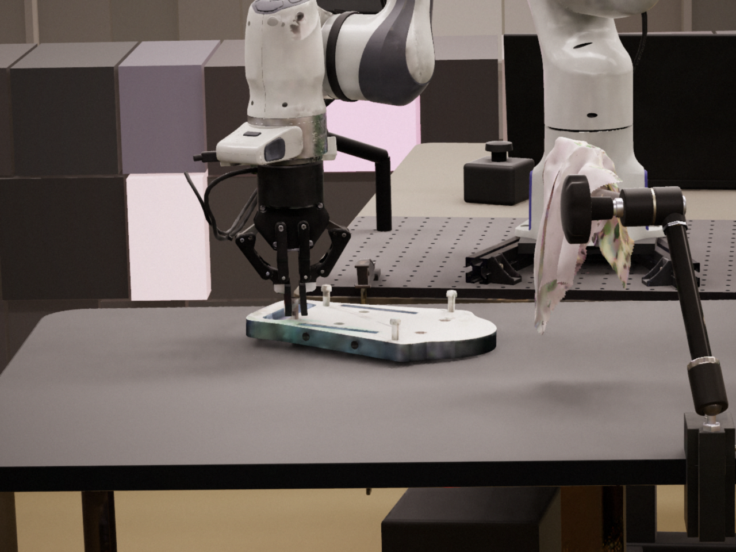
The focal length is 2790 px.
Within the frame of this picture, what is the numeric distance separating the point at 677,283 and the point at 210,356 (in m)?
0.646

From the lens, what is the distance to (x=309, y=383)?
9.731 feet

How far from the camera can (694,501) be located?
103.39 inches

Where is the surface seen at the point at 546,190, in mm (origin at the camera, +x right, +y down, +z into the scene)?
(187, -89, 2919)

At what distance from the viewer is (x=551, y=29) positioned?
3451 millimetres

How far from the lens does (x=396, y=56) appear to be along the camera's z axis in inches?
120.50

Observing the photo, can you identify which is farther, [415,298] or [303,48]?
[415,298]

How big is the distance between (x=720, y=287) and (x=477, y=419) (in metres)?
0.659

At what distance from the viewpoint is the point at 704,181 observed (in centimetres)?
409.1

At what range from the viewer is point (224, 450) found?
8.901ft

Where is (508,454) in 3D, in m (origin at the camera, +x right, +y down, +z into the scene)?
(0.134, 0.171, 2.674)

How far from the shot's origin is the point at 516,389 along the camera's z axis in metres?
2.918

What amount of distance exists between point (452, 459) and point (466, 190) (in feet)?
4.558

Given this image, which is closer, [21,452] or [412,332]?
[21,452]

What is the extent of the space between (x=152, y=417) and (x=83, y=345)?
34.2 cm

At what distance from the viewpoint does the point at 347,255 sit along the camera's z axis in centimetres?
359.7

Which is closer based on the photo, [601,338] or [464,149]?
[601,338]
